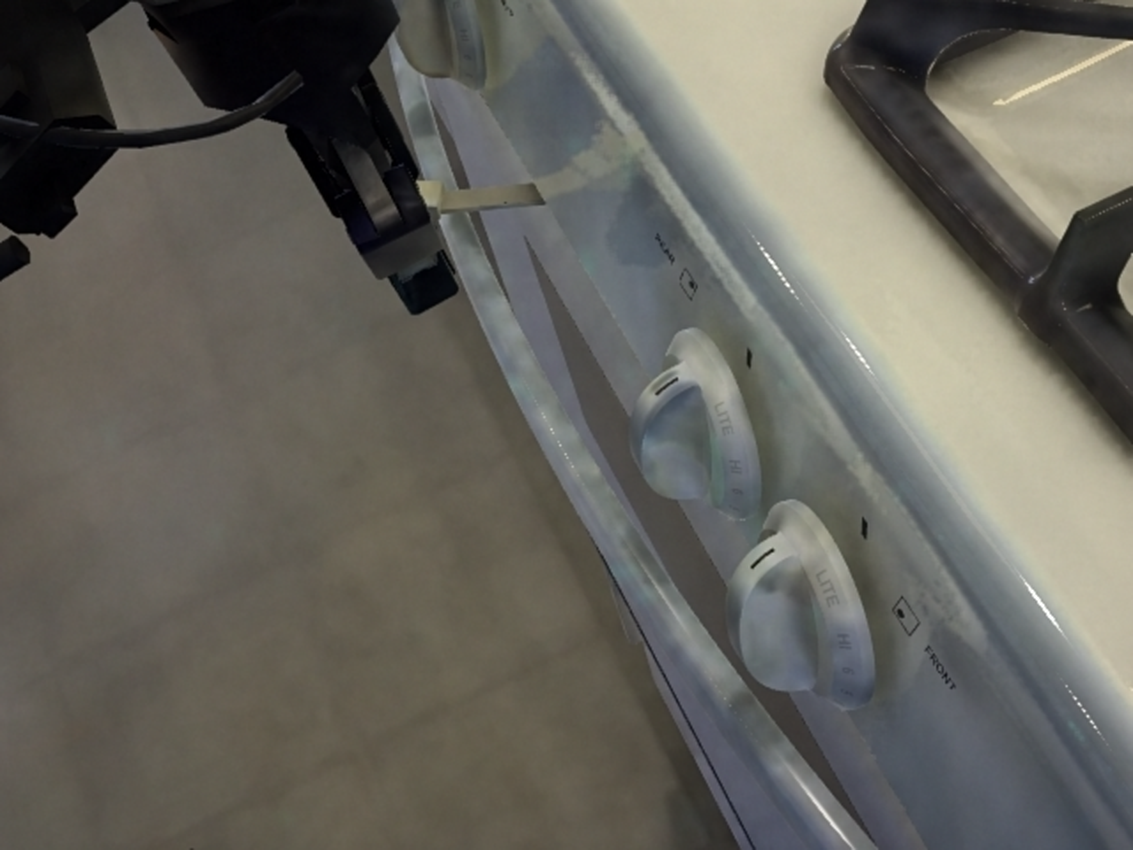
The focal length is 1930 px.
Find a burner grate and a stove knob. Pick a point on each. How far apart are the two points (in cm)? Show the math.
Burner grate: pixel (1077, 271), depth: about 47.0 cm
Stove knob: pixel (707, 438), depth: about 56.4 cm
Difference across the image: about 9.3 cm
Depth difference = 56.4 - 47.0 = 9.4 cm
Distance = sqrt(difference across the image^2 + depth difference^2) = sqrt(9.3^2 + 9.4^2) = 13.2 cm
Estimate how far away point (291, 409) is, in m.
1.869
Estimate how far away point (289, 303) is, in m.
1.970
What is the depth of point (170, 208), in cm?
212.6
